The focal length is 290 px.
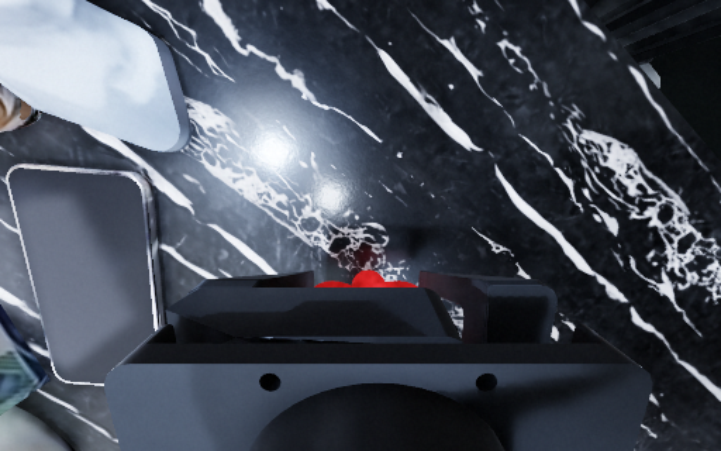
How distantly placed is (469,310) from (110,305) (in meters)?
0.21

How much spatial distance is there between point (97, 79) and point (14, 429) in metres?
0.24

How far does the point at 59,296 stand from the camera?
0.17 m

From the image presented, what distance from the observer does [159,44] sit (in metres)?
0.14

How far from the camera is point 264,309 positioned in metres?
0.07

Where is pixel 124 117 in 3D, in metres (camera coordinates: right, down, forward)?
(-0.118, -0.054, 0.143)

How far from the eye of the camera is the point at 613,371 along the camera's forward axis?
0.05m

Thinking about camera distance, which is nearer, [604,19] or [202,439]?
[202,439]

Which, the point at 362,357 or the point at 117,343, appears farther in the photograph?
the point at 117,343

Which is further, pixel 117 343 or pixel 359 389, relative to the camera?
pixel 117 343

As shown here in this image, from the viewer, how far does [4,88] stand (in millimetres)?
144

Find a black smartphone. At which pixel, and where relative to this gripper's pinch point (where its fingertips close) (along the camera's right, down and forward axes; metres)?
(88, 330), offset (-0.175, 0.035, 0.022)

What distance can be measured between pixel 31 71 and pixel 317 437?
0.21 m

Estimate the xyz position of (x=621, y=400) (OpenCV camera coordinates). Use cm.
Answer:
(4.9, 3.3, 5.4)

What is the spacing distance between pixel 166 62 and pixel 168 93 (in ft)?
0.06

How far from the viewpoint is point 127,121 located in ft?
0.47

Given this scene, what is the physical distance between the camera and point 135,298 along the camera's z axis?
175 millimetres

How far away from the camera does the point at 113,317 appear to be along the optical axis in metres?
0.18
